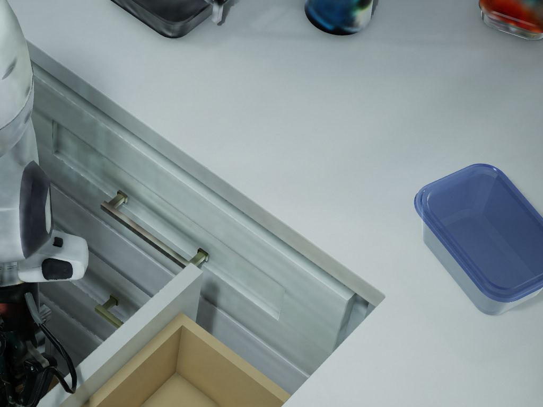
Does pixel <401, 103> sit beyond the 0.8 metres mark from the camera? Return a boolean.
True
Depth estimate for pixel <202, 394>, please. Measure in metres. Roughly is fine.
1.7
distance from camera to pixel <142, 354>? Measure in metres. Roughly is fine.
1.6
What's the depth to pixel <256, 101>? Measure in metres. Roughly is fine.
1.7
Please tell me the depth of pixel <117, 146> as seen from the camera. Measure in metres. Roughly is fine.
1.8
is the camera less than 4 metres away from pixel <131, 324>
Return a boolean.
True
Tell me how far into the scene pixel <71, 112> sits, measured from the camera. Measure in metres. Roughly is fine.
1.8
